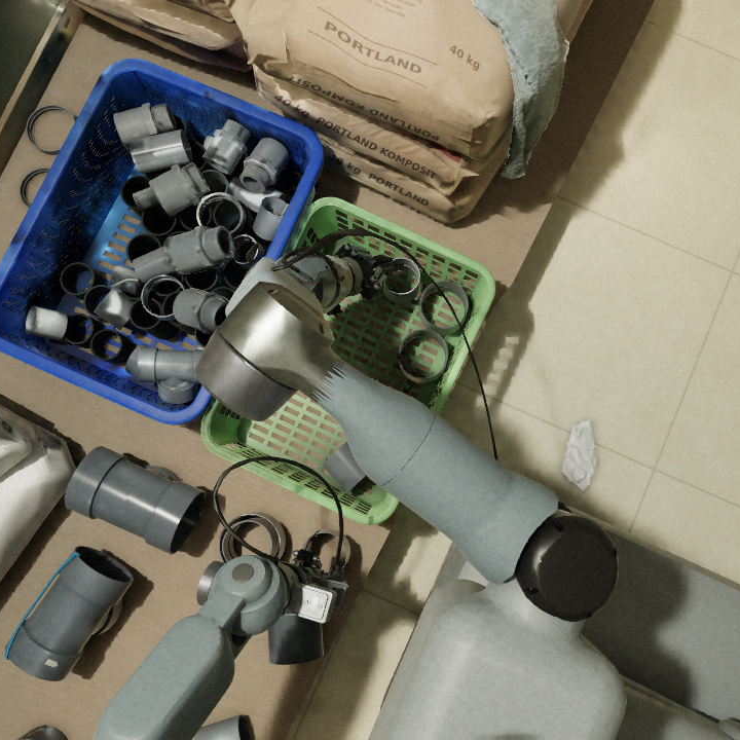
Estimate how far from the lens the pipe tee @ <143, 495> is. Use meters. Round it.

approximately 1.2 meters

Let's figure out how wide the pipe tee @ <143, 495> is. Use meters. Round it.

approximately 0.1 meters

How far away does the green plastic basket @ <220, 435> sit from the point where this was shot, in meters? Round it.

approximately 1.3 meters

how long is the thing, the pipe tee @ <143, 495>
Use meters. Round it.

approximately 0.2 meters

